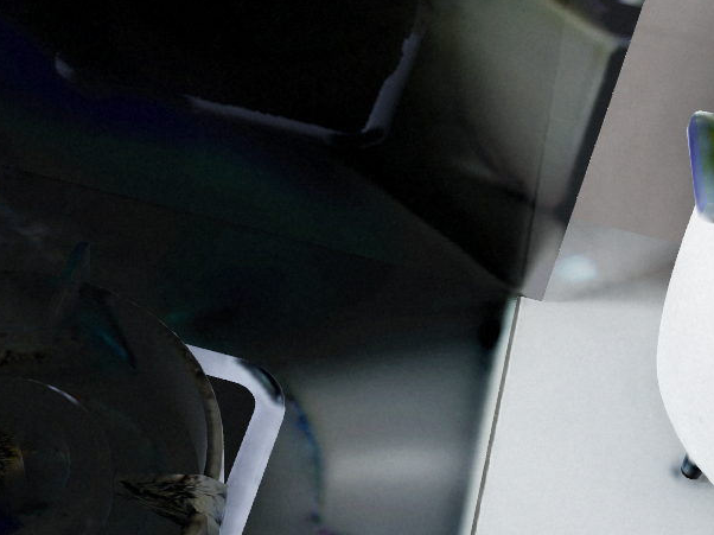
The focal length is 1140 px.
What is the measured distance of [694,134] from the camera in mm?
565

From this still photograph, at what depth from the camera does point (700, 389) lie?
1.915 ft

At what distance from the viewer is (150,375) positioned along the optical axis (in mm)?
622

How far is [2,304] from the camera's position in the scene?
2.041 ft

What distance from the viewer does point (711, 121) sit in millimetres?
568

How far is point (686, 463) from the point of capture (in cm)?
62.7

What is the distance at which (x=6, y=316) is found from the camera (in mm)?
628
